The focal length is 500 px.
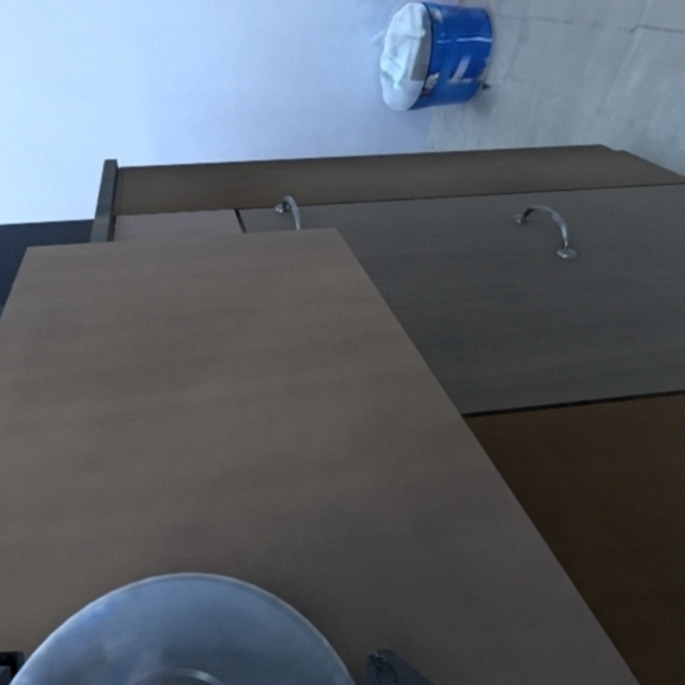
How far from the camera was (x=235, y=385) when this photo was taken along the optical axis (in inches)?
6.30

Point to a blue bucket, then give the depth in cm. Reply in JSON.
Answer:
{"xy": [449, 27], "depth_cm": 132.0}

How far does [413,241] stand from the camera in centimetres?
63.1

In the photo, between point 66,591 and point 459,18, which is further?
point 459,18

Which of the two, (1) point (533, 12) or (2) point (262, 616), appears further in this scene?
(1) point (533, 12)

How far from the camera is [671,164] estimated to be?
0.964m

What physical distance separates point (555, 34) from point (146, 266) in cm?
122.0

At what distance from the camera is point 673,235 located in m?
0.715

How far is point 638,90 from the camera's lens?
1013mm

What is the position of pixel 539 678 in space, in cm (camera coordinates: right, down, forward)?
(3.6, 6.8, 10.6)

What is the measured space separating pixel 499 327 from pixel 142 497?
0.426 meters

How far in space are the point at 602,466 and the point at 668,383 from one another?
129 mm

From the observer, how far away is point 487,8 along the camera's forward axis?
1.378 meters

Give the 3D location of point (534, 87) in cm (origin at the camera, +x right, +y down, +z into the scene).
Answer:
(36.6, -53.6, 124.3)

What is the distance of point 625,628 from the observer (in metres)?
0.286

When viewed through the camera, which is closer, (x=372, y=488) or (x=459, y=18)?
(x=372, y=488)

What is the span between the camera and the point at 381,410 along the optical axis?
16.1 cm
